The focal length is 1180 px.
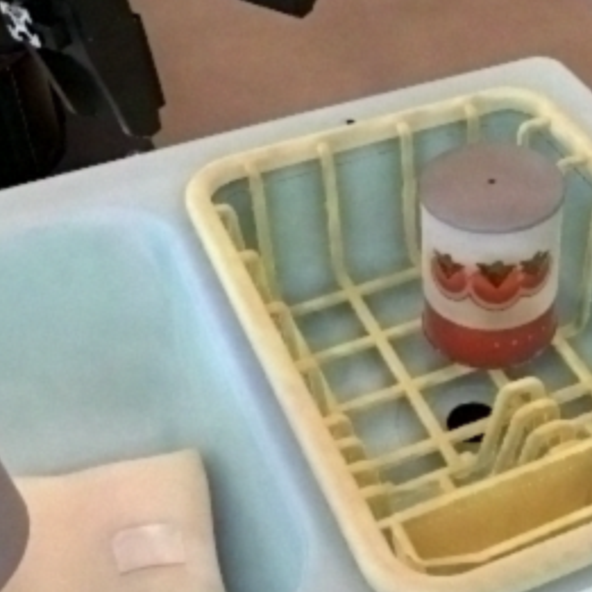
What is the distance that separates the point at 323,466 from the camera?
0.294m

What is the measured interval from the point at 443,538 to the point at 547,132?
0.168m

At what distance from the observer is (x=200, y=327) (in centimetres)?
35.8

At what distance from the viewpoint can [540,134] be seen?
0.409 m

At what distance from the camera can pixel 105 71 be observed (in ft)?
0.942

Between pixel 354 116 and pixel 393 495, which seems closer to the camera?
pixel 393 495

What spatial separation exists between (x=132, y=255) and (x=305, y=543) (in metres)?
0.141

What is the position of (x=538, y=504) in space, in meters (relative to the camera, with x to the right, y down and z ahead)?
(0.062, 0.054, 0.302)

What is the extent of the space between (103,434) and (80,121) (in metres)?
0.271

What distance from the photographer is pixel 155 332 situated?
41.4cm

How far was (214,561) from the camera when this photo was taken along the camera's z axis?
0.342 m

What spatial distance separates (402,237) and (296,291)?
4.4cm

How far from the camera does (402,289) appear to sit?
428 millimetres

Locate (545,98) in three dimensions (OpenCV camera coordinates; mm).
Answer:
(87, -69, 405)

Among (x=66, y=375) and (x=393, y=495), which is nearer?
(x=393, y=495)

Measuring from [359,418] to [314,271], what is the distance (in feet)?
0.216

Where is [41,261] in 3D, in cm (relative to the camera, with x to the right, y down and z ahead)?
(-8.0, -1.1, 39.3)

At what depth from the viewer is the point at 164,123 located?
63.1 centimetres

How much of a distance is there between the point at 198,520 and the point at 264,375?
0.167ft

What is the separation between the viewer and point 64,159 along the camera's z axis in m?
0.599
